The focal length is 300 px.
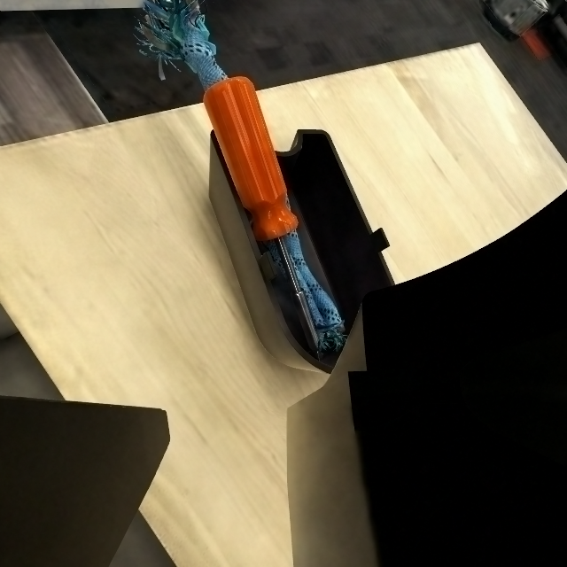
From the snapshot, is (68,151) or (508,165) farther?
(508,165)

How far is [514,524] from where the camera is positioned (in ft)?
0.042

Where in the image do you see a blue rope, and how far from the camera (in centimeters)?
(178, 12), 15.5 centimeters

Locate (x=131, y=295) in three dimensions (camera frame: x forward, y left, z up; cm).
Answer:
(19.5, 9.9, -0.8)

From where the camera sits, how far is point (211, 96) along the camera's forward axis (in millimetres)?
155

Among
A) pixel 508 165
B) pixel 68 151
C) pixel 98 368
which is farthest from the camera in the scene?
pixel 508 165

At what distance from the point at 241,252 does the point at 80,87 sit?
4.569ft

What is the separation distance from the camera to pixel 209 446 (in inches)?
7.36

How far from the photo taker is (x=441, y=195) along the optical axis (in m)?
0.370

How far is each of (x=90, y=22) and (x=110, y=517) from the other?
1789mm

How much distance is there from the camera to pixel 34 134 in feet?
3.325

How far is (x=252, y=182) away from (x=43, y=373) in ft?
0.930

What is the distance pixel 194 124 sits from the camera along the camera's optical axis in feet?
0.834

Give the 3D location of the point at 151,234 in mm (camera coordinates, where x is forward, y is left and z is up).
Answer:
(212, 94, 35)

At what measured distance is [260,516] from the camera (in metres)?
0.186

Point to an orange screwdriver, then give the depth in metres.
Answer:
(248, 175), 0.166 metres

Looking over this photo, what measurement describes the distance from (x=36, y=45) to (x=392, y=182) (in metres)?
1.505

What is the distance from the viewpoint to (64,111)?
107.7cm

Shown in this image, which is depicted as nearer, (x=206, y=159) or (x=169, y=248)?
(x=169, y=248)
